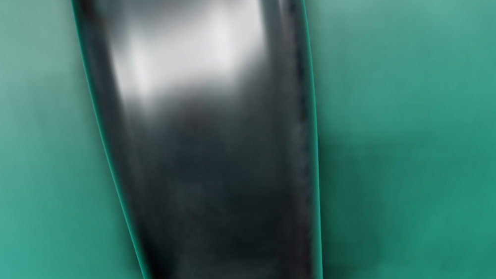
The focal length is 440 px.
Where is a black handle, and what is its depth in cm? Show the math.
Pixel: (201, 138)
Opposite edges: (110, 170), (317, 138)
Span in the image = √((317 - 110)² + (170 - 138)²) = 209 px
True span ≈ 3.9 cm
Depth = focal length · true span / span in the image = 440 · 3.9 / 209 = 8.2 cm
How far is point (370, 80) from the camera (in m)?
0.088
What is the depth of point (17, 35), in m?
0.085
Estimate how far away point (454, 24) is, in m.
0.082
